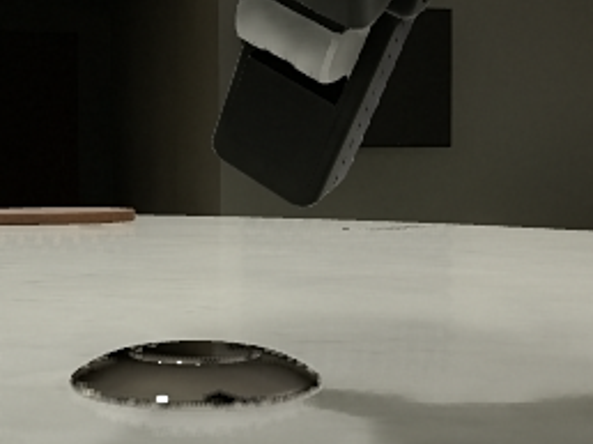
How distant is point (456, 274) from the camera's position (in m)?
0.413

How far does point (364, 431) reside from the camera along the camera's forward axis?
0.158 metres

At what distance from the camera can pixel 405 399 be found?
18.1 cm

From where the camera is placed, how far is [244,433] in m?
0.154

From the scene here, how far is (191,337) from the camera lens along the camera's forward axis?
24.6 cm

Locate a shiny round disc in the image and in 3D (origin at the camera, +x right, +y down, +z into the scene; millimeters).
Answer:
[230, 355], at (-12, 25, 184)

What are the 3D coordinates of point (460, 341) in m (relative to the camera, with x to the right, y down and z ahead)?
(0.038, 0.028, 0.246)

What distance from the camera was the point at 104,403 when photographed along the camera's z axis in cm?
17.1

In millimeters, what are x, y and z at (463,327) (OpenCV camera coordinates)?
(42, 28, 268)

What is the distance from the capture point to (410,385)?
0.193 metres

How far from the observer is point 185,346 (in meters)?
0.192
